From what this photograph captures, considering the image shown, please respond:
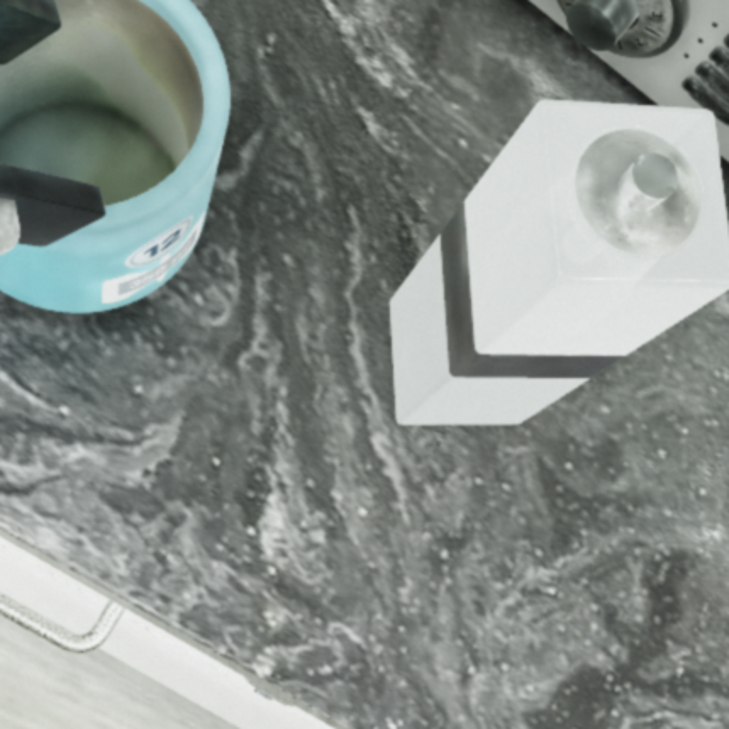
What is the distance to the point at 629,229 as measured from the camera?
276mm

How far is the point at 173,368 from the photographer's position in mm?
400

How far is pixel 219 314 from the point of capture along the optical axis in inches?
16.08

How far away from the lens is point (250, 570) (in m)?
0.388

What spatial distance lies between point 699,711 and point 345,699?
12.5cm

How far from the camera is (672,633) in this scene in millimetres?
413

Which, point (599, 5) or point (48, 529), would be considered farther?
point (599, 5)

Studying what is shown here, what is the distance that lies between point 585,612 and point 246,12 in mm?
245

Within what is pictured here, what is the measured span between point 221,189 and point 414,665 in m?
0.175

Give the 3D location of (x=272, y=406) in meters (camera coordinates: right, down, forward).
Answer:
(-0.031, 0.014, 0.404)

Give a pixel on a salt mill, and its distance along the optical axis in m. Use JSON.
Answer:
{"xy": [553, 273], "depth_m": 0.271}

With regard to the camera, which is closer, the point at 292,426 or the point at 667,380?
the point at 292,426

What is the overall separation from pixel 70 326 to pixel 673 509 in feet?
0.716

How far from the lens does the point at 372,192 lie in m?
0.433

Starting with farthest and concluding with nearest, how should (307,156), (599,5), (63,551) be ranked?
1. (307,156)
2. (599,5)
3. (63,551)

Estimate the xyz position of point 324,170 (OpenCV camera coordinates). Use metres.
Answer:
(-0.014, -0.069, 0.431)

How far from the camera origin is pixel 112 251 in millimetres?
337

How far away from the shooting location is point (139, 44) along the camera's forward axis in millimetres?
367
